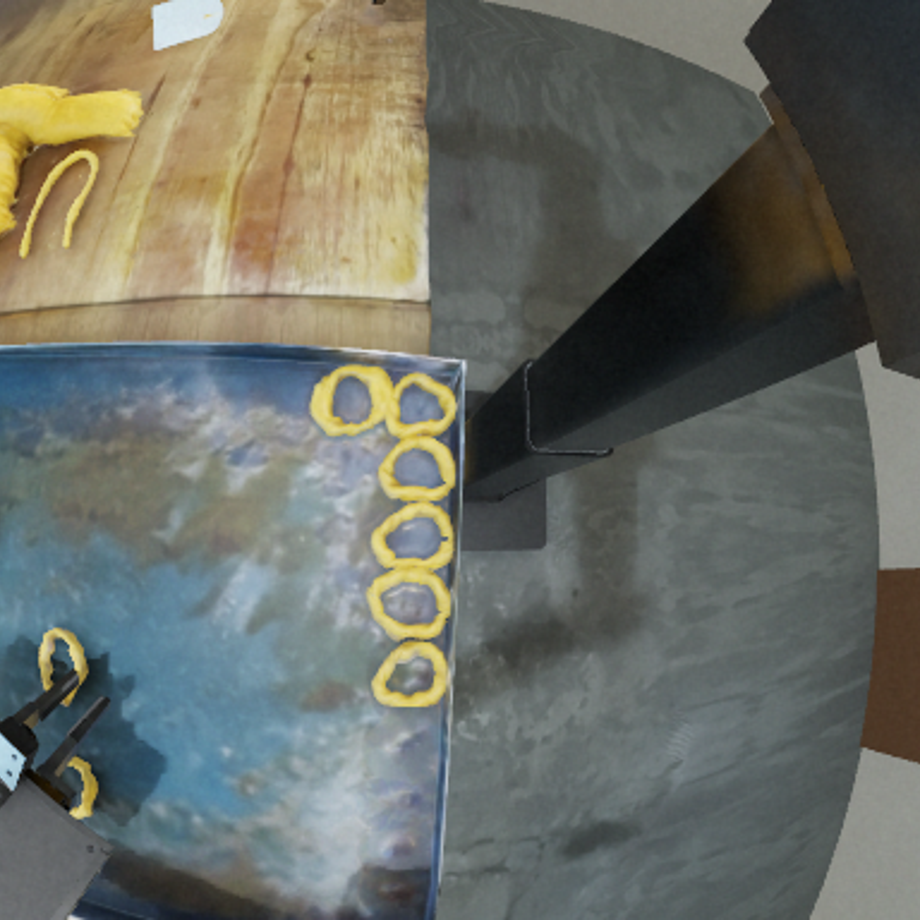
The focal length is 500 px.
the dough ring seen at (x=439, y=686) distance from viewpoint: 341mm.
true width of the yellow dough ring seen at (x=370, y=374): 57mm.
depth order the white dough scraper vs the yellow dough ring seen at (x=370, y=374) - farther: The white dough scraper.
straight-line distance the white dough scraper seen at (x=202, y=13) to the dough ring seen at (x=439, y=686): 838mm.
